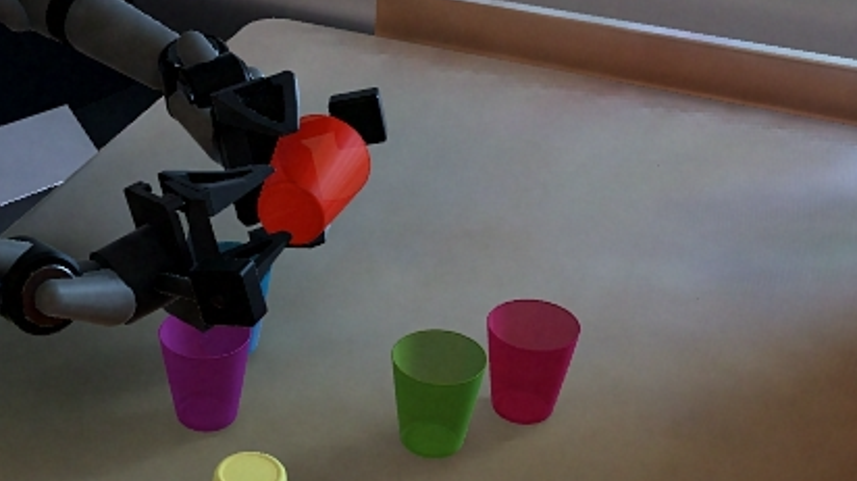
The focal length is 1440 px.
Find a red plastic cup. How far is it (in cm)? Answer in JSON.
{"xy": [327, 159], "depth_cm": 107.4}
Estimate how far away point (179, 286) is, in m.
0.968
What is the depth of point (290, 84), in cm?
110.2
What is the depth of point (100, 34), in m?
1.317
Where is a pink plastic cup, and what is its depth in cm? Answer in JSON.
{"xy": [548, 340], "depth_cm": 123.9}
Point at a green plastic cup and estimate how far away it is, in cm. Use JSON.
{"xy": [425, 363], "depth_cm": 120.6}
